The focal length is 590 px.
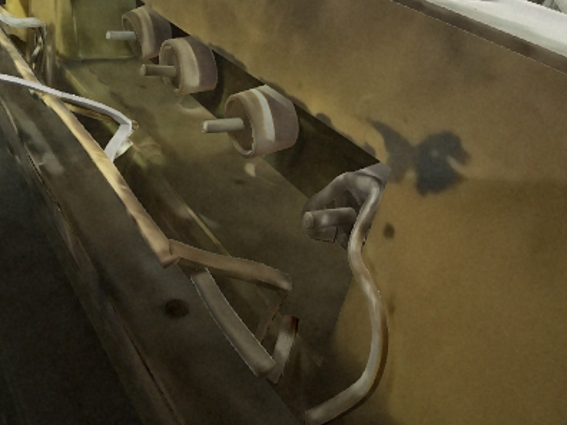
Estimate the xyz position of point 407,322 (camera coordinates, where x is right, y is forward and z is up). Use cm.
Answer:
(4.7, 22.9, -4.2)

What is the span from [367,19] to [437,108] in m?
0.047

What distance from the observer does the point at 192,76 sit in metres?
0.455

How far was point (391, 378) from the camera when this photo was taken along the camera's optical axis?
0.241 metres

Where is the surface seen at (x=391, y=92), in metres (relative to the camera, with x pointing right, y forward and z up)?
(0.039, 0.219, 0.044)

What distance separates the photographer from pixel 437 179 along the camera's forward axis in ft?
0.683

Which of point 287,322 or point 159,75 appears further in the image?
point 159,75

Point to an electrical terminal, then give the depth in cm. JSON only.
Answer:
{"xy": [272, 125], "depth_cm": 38.0}

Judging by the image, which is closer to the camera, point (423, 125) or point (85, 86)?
point (423, 125)

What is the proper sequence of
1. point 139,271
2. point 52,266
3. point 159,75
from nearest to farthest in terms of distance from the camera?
point 52,266 < point 139,271 < point 159,75

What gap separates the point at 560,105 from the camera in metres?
0.171

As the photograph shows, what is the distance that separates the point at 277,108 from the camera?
0.381 m

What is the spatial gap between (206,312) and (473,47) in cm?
16.1

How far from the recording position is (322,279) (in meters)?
0.342

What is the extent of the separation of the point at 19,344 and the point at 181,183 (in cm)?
19.6

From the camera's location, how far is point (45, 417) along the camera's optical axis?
20.2cm

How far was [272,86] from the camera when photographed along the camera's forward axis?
278mm

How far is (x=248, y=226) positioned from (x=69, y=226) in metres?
0.112
